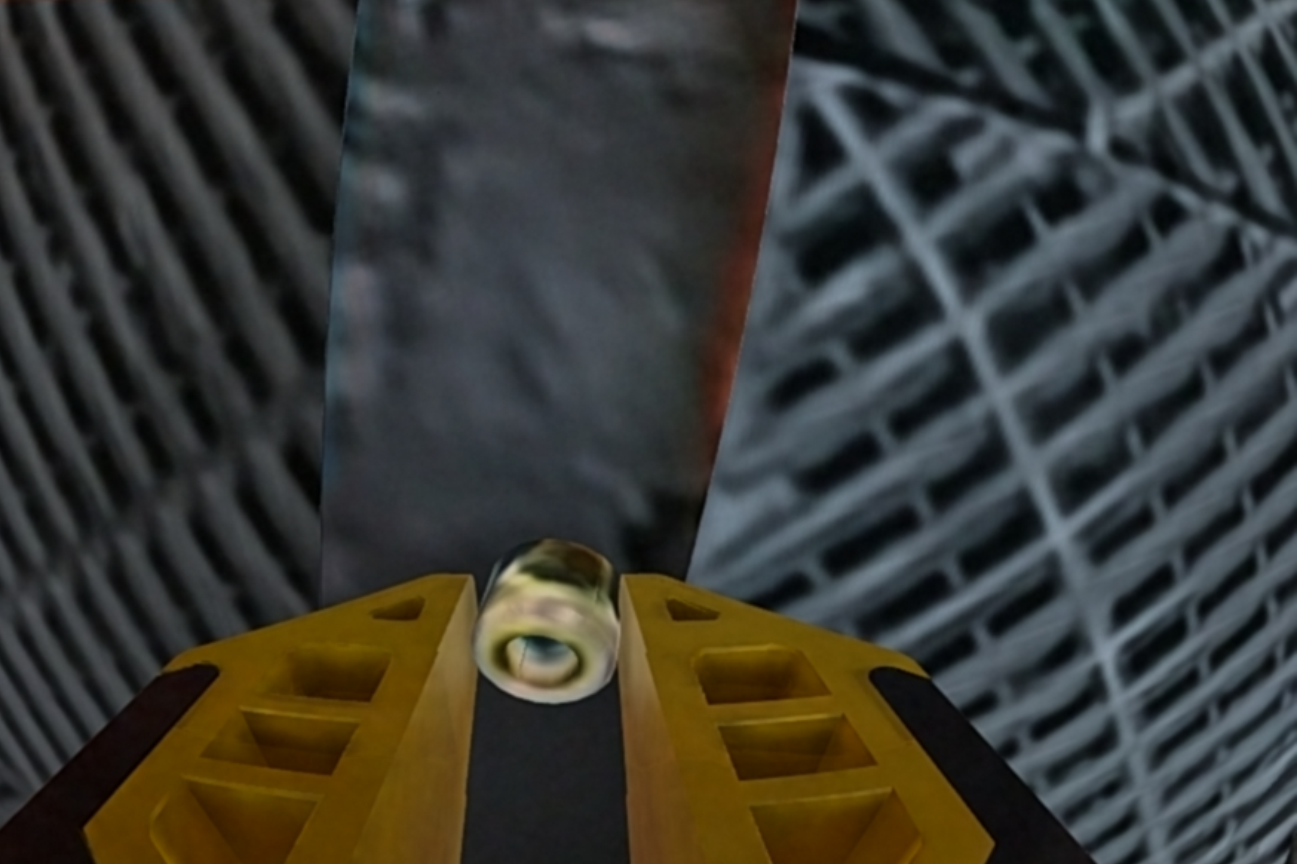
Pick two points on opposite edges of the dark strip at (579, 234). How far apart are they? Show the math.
Physical size ≈ 6.4 cm
Edges: (335, 207), (759, 254)
Size in the image = √((759 - 335)² + (254 - 207)²) = 427 px
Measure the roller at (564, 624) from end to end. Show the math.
Physical size ≈ 1.7 cm
Edges: (482, 601), (618, 640)
Size in the image = √((618 - 482)² + (640 - 601)²) = 141 px
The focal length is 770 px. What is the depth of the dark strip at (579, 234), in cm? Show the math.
Depth = focal length × physical size / size in the image = 770 × 6.4 / 427 = 11.5 cm
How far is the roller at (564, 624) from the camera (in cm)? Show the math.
Depth = focal length × physical size / size in the image = 770 × 1.7 / 141 = 9.3 cm
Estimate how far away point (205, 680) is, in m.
0.06
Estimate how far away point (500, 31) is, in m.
0.11
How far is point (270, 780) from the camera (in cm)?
4.8
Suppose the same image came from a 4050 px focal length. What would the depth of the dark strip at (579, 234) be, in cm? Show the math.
Depth = focal length × physical size / size in the image = 4050 × 6.4 / 427 = 60.7 cm
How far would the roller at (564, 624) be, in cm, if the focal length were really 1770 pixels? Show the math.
Depth = focal length × physical size / size in the image = 1770 × 1.7 / 141 = 21.3 cm
